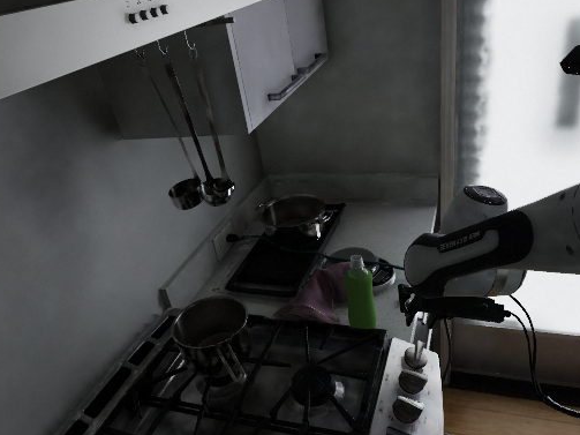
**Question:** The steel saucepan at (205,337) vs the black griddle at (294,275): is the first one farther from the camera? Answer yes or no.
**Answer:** no

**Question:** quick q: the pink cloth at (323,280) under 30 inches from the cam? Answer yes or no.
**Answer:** no

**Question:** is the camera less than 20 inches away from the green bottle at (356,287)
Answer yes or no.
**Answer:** no

